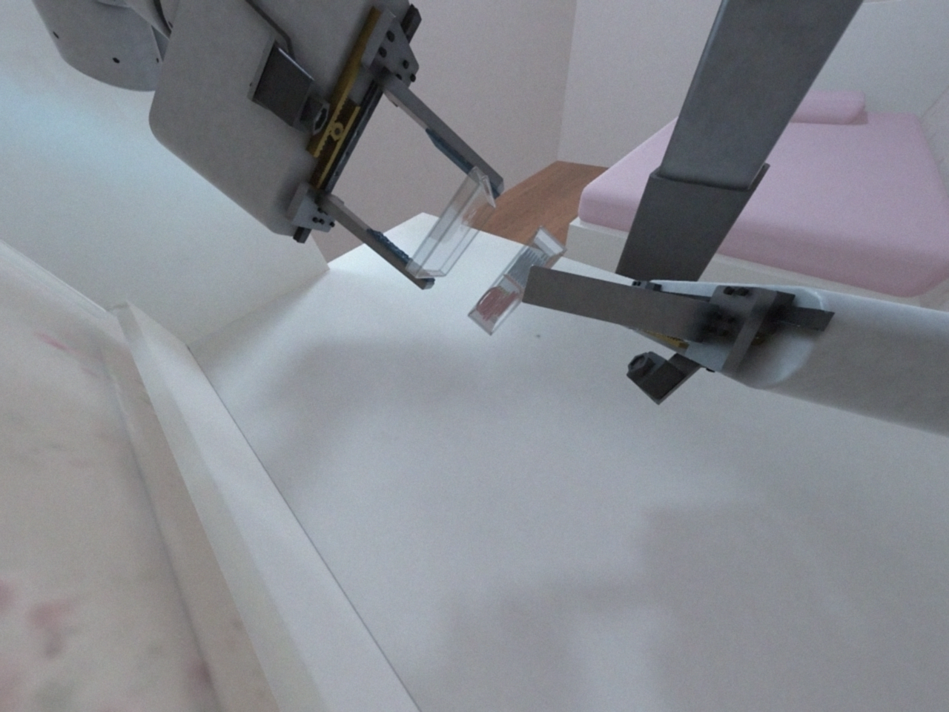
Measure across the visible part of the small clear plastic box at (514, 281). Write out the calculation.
Real span ~ 6.2 cm
Endpoints: (477, 324), (554, 236)
Span in pixels = sqrt((554 - 477)**2 + (324 - 236)**2) = 117 px
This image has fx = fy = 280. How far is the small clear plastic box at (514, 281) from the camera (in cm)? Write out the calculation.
Distance = focal length * real span / span in pixels = 280 * 6.2 / 117 = 14.8 cm
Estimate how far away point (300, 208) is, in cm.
17.8
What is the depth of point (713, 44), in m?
0.332
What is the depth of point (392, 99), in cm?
17.1
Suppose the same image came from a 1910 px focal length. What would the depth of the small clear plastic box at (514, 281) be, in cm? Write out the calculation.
Distance = focal length * real span / span in pixels = 1910 * 6.2 / 117 = 101.2 cm
